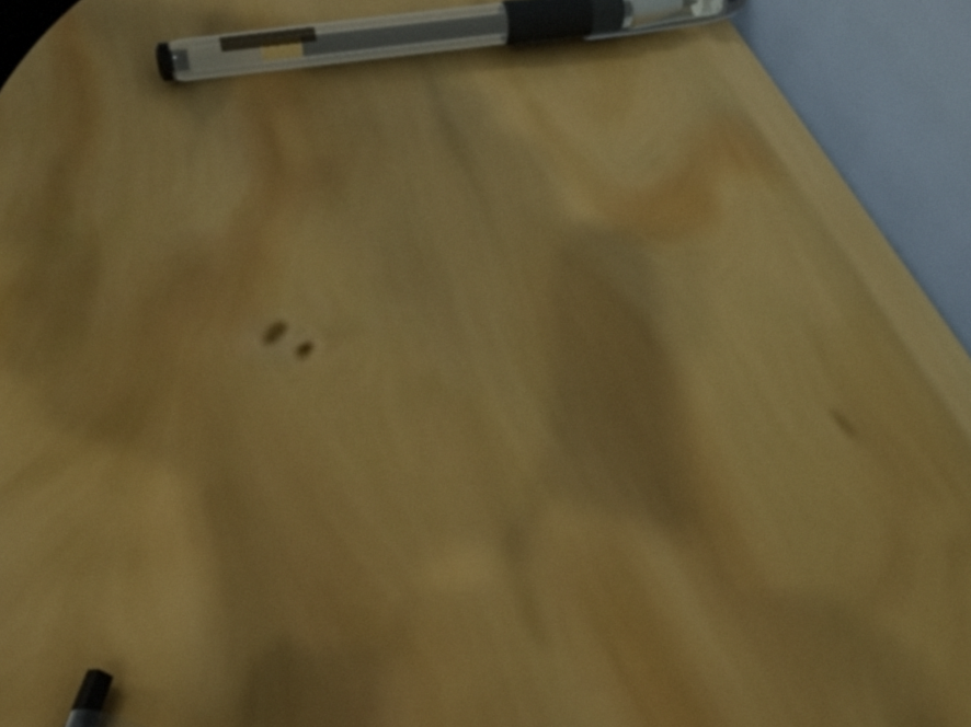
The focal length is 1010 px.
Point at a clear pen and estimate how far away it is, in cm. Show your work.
Position in the image: (209, 55)
Opposite edges: (156, 60), (592, 13)
Size in the image = sqrt((592 - 156)^2 + (60 - 13)^2) = 439 px
True size: about 10.6 cm
Depth = focal length * true size / size in the image = 1010 * 10.6 / 439 = 24.4 cm
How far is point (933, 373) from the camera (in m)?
0.20
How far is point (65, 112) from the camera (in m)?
0.23
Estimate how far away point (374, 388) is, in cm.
19.2
